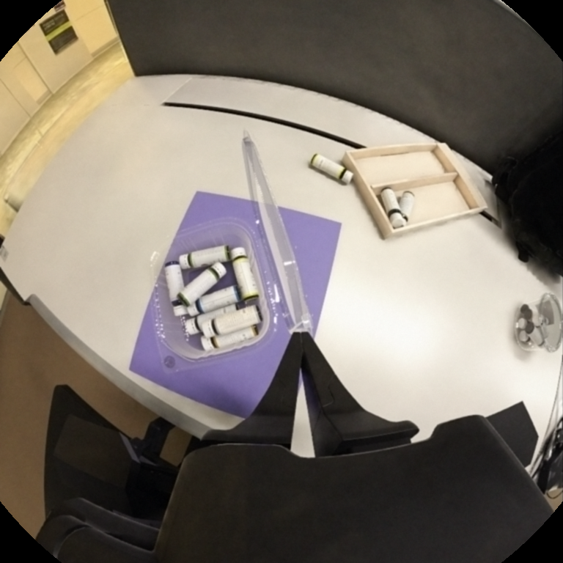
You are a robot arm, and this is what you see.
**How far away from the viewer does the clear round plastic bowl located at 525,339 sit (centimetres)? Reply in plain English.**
From the viewpoint of this photo, the clear round plastic bowl located at 525,339 is 31 cm away.

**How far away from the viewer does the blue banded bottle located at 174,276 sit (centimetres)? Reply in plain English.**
From the viewpoint of this photo, the blue banded bottle located at 174,276 is 33 cm away.

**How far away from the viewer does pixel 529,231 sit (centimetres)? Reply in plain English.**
From the viewpoint of this photo, pixel 529,231 is 33 cm away.

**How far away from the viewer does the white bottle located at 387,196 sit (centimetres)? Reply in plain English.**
From the viewpoint of this photo, the white bottle located at 387,196 is 37 cm away.

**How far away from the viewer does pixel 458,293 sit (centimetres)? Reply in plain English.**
From the viewpoint of this photo, pixel 458,293 is 36 cm away.

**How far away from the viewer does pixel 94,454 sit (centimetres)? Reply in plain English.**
From the viewpoint of this photo, pixel 94,454 is 5 cm away.

